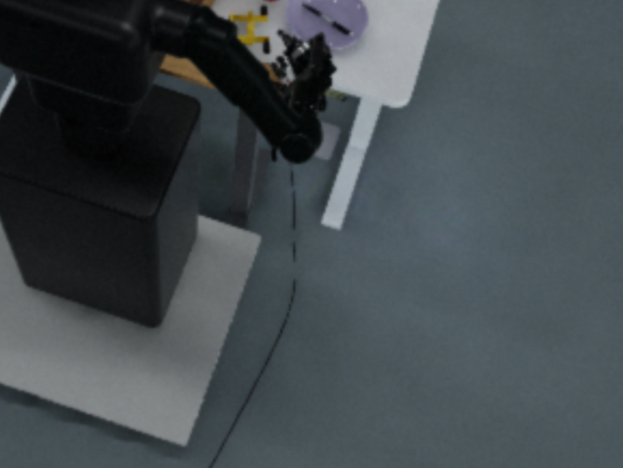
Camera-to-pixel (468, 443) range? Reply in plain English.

Maybe 276 cm.

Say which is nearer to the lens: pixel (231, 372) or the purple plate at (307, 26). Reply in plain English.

The purple plate at (307, 26) sits closer.

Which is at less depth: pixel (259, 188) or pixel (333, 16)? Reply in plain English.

Pixel (333, 16) sits closer.

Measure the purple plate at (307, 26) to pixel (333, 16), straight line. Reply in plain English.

Looks like 7 cm.

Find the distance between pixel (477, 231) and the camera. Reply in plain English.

Somewhere near 302 cm.

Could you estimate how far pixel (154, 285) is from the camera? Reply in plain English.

I'd estimate 242 cm.

